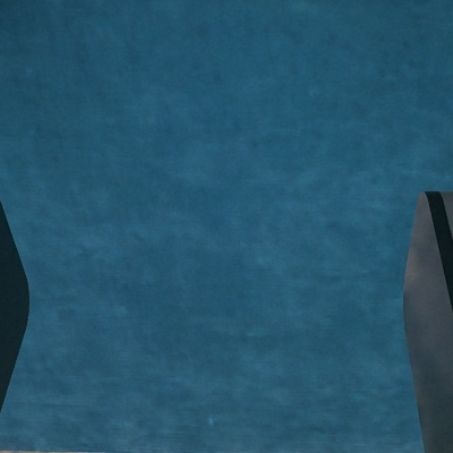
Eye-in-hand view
how far away is the spot at (295,25) from the camera in this shot
A: 15.5 inches
B: 7.6 inches
Answer: A
teleop check: sideways distance from claw to the spot at (295,25)? Use inches.
Answer: Right 0.6 inches
